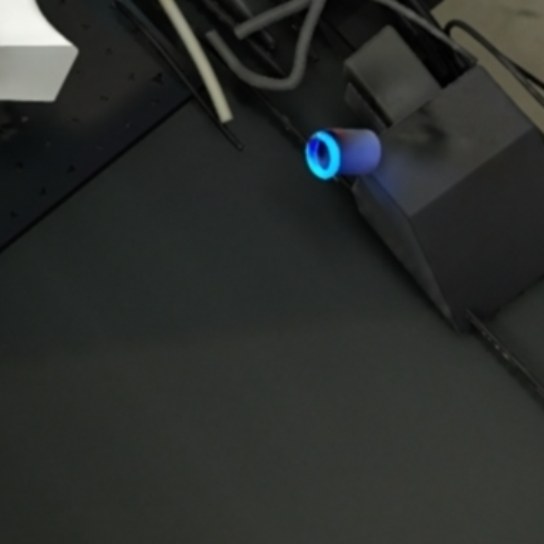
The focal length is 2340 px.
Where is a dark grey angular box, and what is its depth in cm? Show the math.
Pixel: (439, 181)
Opposite edges: (394, 255), (542, 143)
Apparent span = sqrt((542 - 394)^2 + (255 - 143)^2) = 186 px
Real span ≈ 13.4 cm
Distance from the camera = focal length * real span / apparent span = 2340 * 13.4 / 186 = 168.6 cm
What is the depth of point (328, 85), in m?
1.686
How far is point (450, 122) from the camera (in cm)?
157.7
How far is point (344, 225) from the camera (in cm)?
165.3
